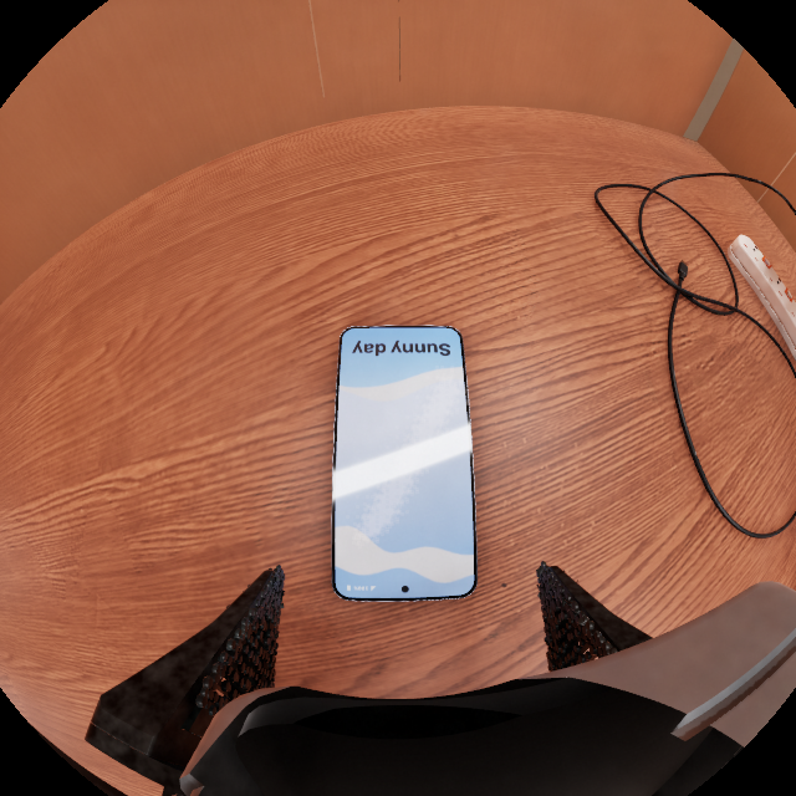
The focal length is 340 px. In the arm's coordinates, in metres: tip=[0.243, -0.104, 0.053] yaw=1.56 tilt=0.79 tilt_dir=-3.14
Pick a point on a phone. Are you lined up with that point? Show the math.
Phone: at (391, 402)
Spot straight below the gripper: (409, 565)
Error right in the picture ≈ -0.010 m
Error up in the picture ≈ 0.089 m
Picture right, in the arm's axes = (cos(yaw), sin(yaw)) = (cos(1.56), sin(1.56)) = (0.011, 1.000)
Picture up, in the arm's axes = (-sin(yaw), cos(yaw)) = (-1.000, 0.011)
Move = error right × picture right + error up × picture up = -0.010 × (0.011, 1.000) + 0.089 × (-1.000, 0.011) = (-0.089, -0.009) m
New position = tip + move = (0.243, -0.104) + (-0.089, -0.009) = (0.154, -0.113) m
Length of the move = √((-0.089)² + (-0.009)²) = 0.089 m
Lined up (within 0.02 m)? 0.089 ≥ 0.02, so no
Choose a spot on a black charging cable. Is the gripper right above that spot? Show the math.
Black charging cable: at (690, 445)
Spot straight below the gripper: (409, 565)
Error right in the picture ≈ 0.206 m
Error up in the picture ≈ 0.055 m
Picture right, in the arm's axes = (cos(yaw), sin(yaw)) = (cos(1.56), sin(1.56)) = (0.011, 1.000)
Picture up, in the arm's axes = (-sin(yaw), cos(yaw)) = (-1.000, 0.011)
Move = error right × picture right + error up × picture up = 0.206 × (0.011, 1.000) + 0.055 × (-1.000, 0.011) = (-0.053, 0.207) m
New position = tip + move = (0.243, -0.104) + (-0.053, 0.207) = (0.190, 0.103) m
Length of the move = √((-0.053)² + 0.207²) = 0.214 m
Lined up (within 0.02 m)? 0.214 ≥ 0.02, so no
